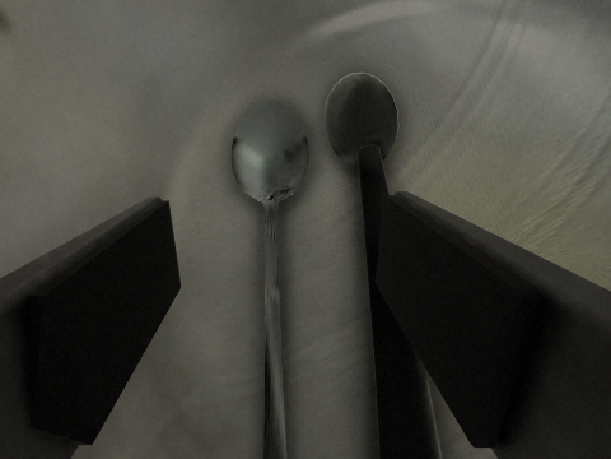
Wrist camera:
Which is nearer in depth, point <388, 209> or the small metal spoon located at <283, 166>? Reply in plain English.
The nearer to the camera, of point <388, 209> and the small metal spoon located at <283, 166>, is point <388, 209>.
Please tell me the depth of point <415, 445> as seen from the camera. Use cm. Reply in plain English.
Point <415, 445> has a depth from the camera of 11.2 cm.
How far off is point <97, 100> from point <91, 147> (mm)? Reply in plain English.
Straight-line distance, point <91, 147> to point <97, 100>: 19 mm.
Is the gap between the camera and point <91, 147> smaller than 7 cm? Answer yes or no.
no
